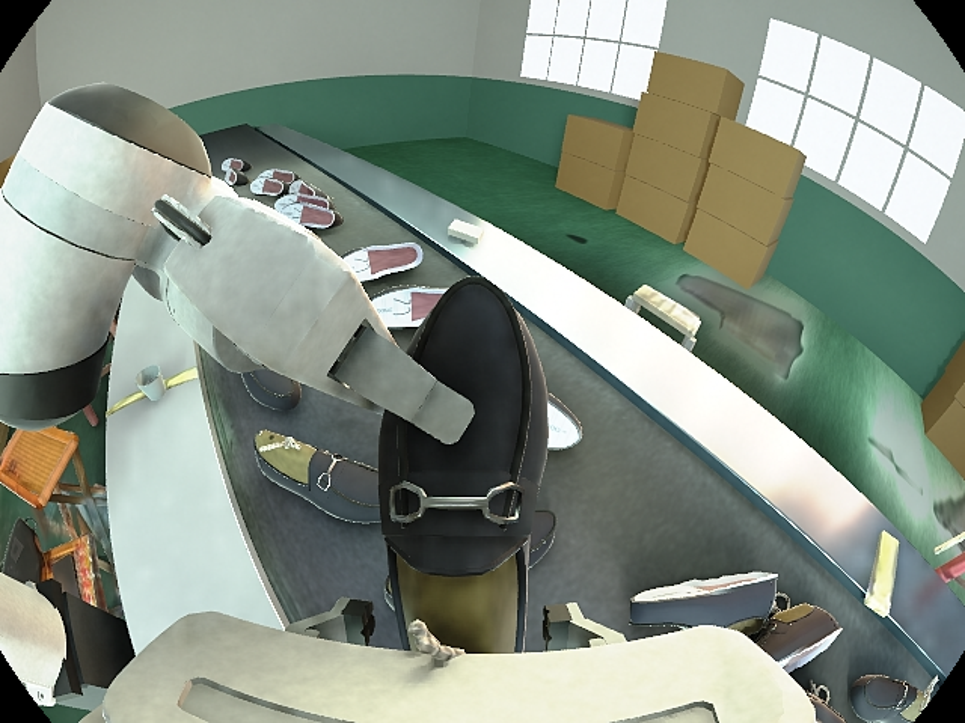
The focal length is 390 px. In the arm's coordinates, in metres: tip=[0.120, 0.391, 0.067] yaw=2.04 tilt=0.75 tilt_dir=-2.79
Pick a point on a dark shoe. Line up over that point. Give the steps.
Dark shoe: at (713, 607)
Going straight down, the gripper lands at: (452, 633)
Error right in the image ≈ 0.310 m
Error up in the image ≈ 0.018 m
Image right, in the arm's axes = (cos(yaw), sin(yaw)) = (cos(2.04), sin(2.04)) = (-0.452, 0.892)
Image up, in the arm's axes = (-sin(yaw), cos(yaw)) = (-0.892, -0.452)
Move = error right × image right + error up × image up = 0.310 × (-0.452, 0.892) + 0.018 × (-0.892, -0.452) = (-0.156, 0.268) m
Target = tip + move = (0.120, 0.391) + (-0.156, 0.268) = (-0.036, 0.659) m
Distance to move = √((-0.156)² + 0.268²) = 0.310 m
Lined up to begin with (within 0.02 m)? 0.310 ≥ 0.02, so no
